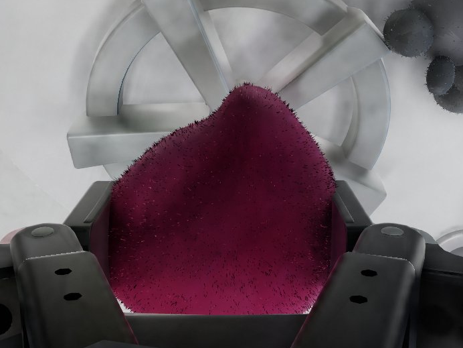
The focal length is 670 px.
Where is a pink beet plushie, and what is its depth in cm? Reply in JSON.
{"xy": [213, 244], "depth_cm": 13.9}
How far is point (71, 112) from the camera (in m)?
0.302
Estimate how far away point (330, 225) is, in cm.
15.3
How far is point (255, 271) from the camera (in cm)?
14.2
